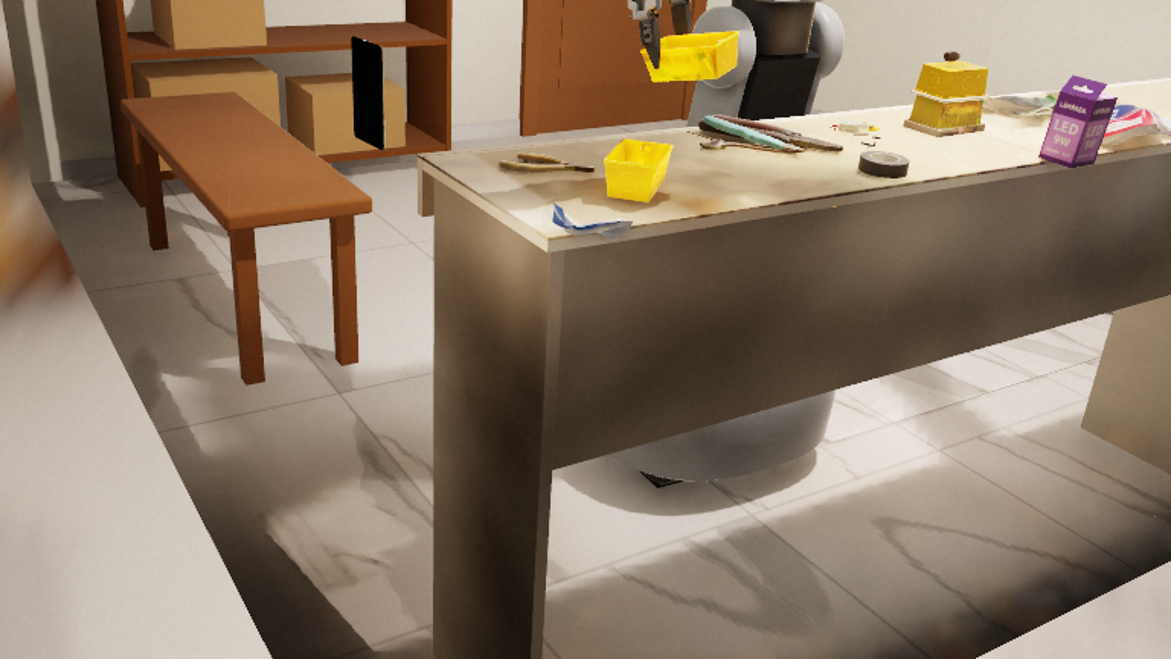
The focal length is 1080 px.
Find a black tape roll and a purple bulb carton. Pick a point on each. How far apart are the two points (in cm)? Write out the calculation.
Black tape roll: pixel (891, 170), depth ~ 145.8 cm
Purple bulb carton: pixel (1066, 131), depth ~ 156.0 cm
Offset across the image ~ 28.9 cm
Depth offset = 156.0 - 145.8 = 10.2 cm
Distance = sqrt(offset across the image**2 + depth offset**2) = sqrt(28.9**2 + 10.2**2) = 30.6 cm
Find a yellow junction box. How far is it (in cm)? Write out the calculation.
Location: (679, 66)
Edge pixels: (645, 60), (737, 53)
Size in the image = sqrt((737 - 645)**2 + (60 - 53)**2) = 92 px
Real size ~ 11.3 cm
Distance = focal length * real size / size in the image = 1080 * 11.3 / 92 = 132.7 cm
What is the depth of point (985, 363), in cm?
292.0
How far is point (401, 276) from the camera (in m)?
3.218
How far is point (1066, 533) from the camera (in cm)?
221.6
